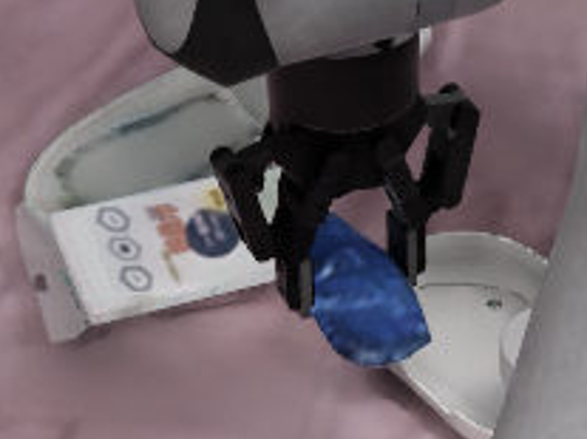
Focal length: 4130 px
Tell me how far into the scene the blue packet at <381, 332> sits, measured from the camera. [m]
2.05m

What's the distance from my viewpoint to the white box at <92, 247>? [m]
2.19m

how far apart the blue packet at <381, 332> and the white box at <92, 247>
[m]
0.21m

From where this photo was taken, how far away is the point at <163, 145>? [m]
2.26m

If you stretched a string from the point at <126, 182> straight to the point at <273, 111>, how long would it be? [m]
0.25m

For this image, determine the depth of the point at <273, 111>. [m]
2.01m

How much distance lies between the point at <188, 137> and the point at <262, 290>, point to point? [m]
0.12m

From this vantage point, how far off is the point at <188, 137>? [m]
2.27m

